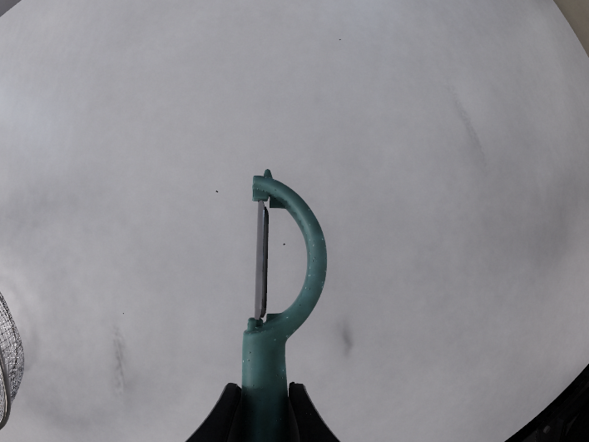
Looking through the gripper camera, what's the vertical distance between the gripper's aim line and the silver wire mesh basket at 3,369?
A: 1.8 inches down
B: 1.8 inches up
A
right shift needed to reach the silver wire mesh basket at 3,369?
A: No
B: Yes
A
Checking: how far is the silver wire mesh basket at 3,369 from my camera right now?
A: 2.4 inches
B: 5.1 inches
B
